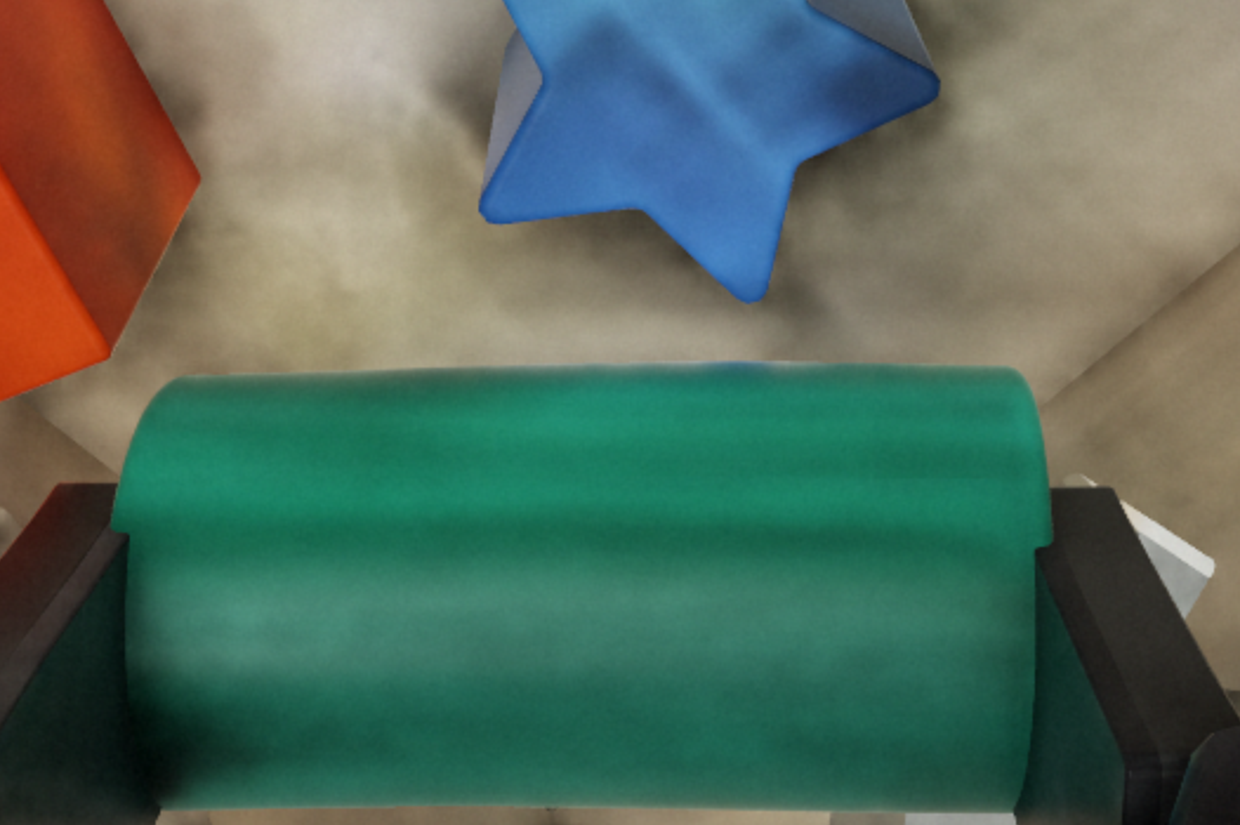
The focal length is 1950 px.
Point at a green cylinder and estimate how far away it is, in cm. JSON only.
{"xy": [717, 540], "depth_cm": 12.4}
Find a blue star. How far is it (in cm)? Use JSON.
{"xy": [682, 104], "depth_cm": 15.0}
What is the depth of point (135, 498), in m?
0.125
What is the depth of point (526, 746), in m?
0.126
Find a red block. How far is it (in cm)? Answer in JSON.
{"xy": [10, 154], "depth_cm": 15.5}
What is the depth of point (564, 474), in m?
0.126
